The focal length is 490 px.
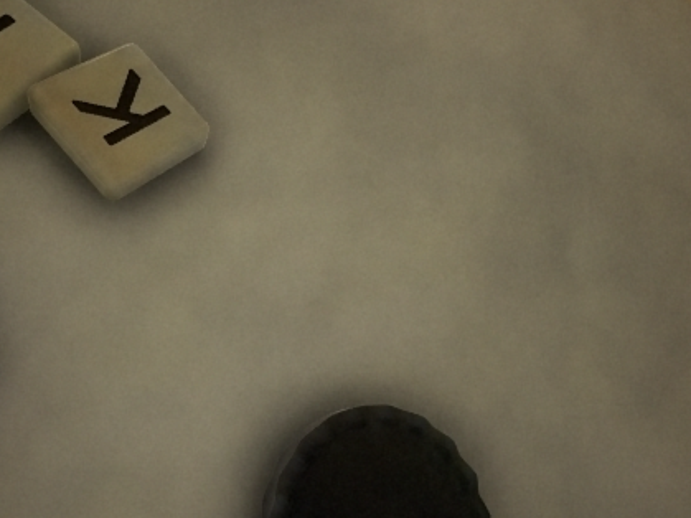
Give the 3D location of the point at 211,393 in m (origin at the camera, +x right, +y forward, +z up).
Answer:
(-0.019, 0.066, -0.019)

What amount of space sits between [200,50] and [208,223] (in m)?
0.034

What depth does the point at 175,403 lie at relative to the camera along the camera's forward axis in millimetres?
63

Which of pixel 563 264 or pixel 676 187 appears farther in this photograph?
pixel 676 187

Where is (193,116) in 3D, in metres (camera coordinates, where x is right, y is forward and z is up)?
(-0.024, 0.075, 0.022)

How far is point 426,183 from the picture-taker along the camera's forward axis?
0.099 m

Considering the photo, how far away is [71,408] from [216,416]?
19 mm

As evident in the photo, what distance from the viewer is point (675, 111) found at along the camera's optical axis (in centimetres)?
14.8

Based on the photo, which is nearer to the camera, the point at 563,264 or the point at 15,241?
the point at 15,241

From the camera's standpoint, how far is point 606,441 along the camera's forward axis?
0.094 meters

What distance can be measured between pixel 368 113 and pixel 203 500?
7.4cm

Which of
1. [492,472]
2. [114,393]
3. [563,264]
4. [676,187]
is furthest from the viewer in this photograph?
[676,187]

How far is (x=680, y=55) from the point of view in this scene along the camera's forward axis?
16.1 centimetres

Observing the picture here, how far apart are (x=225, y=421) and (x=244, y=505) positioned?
0.037 feet

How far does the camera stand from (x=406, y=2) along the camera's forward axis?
117 mm

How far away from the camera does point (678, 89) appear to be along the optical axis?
15.3 centimetres

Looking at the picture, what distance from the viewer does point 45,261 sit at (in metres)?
0.062
